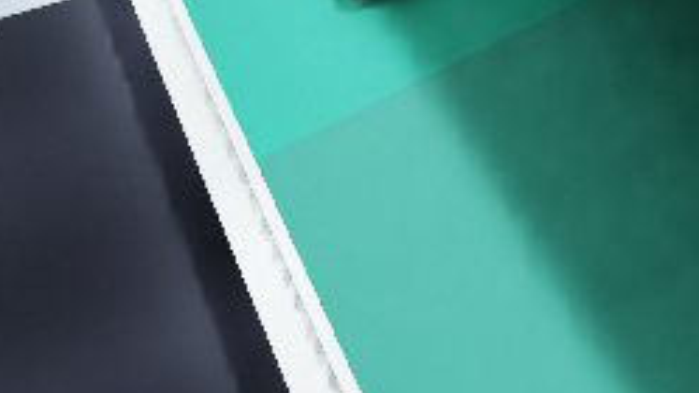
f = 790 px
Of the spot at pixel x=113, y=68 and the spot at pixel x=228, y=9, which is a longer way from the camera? the spot at pixel x=113, y=68
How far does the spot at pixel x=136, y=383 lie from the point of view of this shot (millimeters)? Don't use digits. four hundred eleven millimetres
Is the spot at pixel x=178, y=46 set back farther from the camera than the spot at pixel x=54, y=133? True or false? false
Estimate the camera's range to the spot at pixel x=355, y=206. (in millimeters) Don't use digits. three hundred thirty-one millimetres
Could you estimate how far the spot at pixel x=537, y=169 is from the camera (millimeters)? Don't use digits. three hundred twenty-two millimetres
